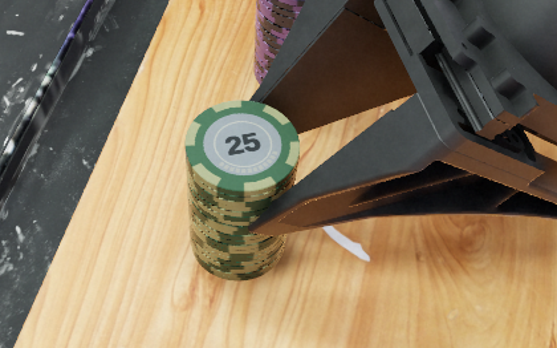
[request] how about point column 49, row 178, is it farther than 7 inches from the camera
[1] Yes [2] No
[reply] 1
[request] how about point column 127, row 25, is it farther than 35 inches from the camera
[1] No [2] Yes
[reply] 1
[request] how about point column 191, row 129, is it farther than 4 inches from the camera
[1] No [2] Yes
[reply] 2
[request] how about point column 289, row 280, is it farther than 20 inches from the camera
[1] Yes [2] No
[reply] 2
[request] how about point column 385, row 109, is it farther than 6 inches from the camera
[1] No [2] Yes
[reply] 2
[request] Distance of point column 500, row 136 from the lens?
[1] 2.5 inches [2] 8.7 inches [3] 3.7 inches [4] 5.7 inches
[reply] 2
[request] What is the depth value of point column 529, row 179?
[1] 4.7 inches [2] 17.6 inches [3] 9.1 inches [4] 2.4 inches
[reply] 3
